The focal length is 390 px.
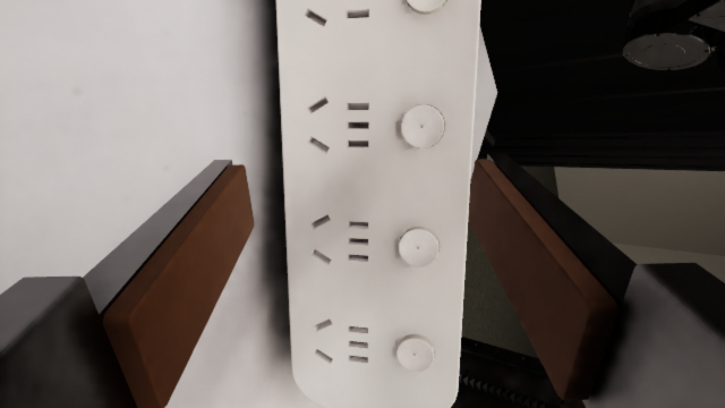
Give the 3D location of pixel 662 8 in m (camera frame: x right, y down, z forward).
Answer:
(0.296, -0.193, 0.386)

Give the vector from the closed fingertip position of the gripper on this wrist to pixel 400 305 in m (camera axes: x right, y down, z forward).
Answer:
(0.015, 0.040, 0.060)

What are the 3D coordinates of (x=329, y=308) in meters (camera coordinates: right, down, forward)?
(-0.013, 0.041, 0.152)

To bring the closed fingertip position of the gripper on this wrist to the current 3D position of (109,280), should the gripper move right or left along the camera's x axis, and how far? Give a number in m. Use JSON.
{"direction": "left", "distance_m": 0.029}

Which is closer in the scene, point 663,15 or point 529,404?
point 663,15

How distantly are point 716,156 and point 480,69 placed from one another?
110.0 centimetres

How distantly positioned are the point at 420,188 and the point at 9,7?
4.74 inches

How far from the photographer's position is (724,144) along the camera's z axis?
3.422 feet

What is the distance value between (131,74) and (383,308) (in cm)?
11.4

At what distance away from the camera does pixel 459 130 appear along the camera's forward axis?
0.423 ft

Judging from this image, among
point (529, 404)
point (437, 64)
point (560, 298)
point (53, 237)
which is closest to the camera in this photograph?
point (560, 298)

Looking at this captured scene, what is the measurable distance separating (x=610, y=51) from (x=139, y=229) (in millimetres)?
1514

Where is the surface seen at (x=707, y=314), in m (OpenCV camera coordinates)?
(0.028, 0.009, 0.032)

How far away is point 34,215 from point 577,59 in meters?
1.525

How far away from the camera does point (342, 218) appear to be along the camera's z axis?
143mm

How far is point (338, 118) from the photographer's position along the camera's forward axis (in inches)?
5.34

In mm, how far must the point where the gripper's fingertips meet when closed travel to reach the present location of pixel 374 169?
52

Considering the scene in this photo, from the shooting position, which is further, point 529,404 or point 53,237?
point 529,404

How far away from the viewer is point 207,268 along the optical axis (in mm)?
62

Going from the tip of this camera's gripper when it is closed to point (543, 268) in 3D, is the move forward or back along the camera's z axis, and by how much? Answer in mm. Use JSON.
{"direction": "back", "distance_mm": 34}

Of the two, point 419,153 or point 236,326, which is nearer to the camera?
point 419,153

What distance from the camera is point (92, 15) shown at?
10.8 cm

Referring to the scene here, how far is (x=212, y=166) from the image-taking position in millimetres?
80

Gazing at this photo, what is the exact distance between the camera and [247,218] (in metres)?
0.083

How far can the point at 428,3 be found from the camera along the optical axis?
4.74 inches

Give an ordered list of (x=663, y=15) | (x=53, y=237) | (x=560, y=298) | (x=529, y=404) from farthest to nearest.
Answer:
(x=529, y=404) → (x=663, y=15) → (x=53, y=237) → (x=560, y=298)
